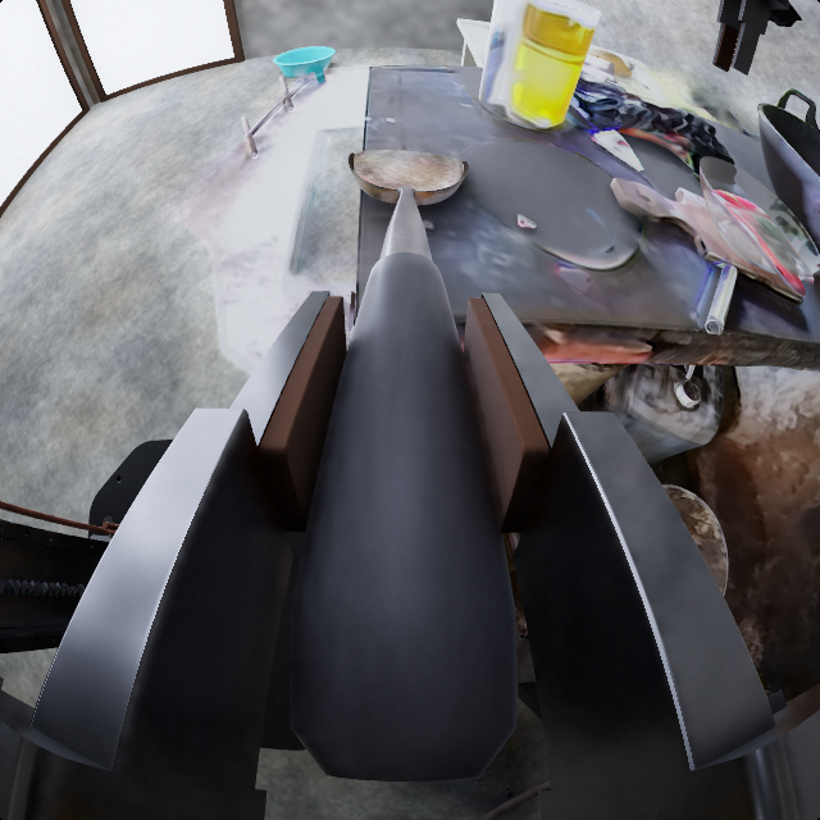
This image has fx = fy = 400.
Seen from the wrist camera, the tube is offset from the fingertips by 28.6cm right.
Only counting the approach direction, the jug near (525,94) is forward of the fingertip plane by 38.1cm.
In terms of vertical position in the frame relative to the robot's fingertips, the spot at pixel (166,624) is further down.
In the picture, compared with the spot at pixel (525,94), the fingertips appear lower.
